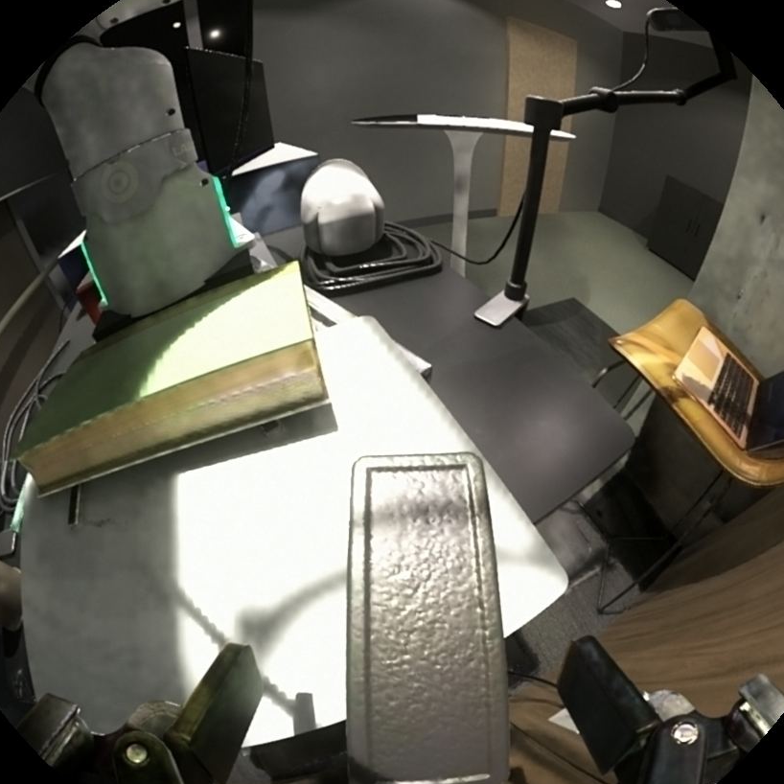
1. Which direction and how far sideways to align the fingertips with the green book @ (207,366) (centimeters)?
left by 8.8 cm
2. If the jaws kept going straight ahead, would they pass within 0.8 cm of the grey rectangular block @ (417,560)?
no
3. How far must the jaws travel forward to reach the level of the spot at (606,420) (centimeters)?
approx. 15.8 cm
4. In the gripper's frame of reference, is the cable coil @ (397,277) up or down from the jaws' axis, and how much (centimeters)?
up by 20.5 cm
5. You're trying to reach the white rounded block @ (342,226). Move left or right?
left
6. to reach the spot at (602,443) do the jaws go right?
yes
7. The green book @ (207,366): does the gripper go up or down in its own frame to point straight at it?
up
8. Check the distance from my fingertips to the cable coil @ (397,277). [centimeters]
approx. 35.2 cm
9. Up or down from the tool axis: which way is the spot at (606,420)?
up
